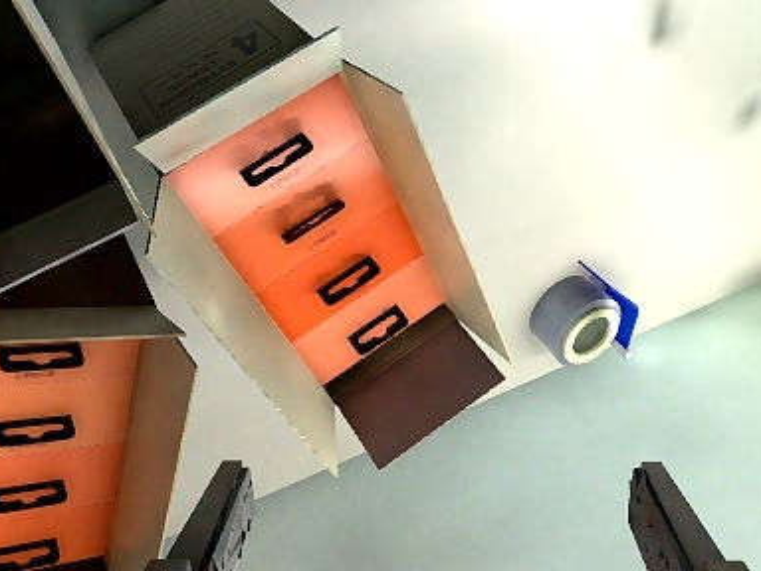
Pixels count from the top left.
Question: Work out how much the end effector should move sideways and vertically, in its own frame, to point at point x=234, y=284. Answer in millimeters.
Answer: left by 112 mm, down by 43 mm

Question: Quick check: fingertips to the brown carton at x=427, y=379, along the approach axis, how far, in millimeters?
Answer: 346 mm

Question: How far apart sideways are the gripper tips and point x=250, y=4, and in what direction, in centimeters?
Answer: left by 11.3 cm

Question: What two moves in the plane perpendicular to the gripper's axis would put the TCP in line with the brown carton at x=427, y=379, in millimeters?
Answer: left by 2 mm, down by 141 mm

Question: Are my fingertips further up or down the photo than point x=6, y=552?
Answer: up

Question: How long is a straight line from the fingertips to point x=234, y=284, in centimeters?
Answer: 29.4 cm

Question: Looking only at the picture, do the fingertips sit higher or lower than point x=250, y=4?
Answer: lower

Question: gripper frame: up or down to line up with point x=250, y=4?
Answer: up

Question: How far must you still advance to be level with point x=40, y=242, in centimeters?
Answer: 18.6 cm

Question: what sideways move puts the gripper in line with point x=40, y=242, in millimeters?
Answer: left by 177 mm

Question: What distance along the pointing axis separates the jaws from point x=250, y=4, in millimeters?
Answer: 369 mm

